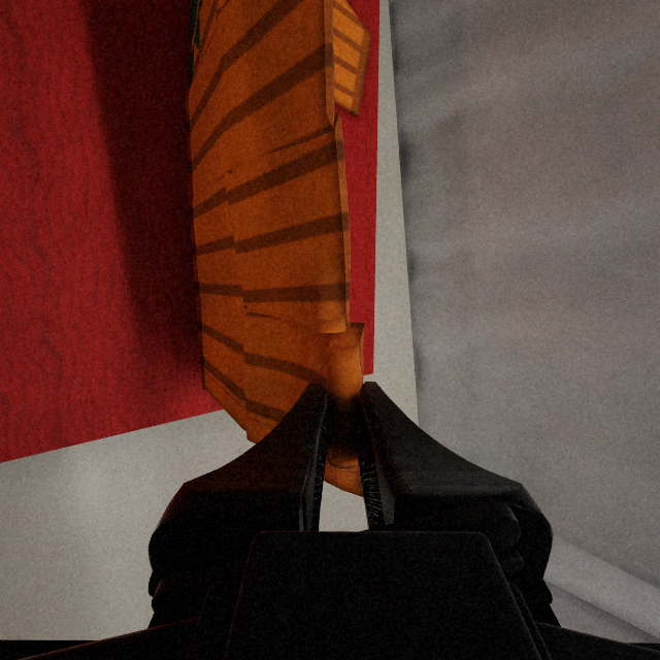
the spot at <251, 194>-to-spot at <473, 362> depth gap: 46 centimetres
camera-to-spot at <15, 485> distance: 31 centimetres
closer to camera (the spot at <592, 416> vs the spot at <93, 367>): the spot at <93, 367>
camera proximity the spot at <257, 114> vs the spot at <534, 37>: the spot at <257, 114>
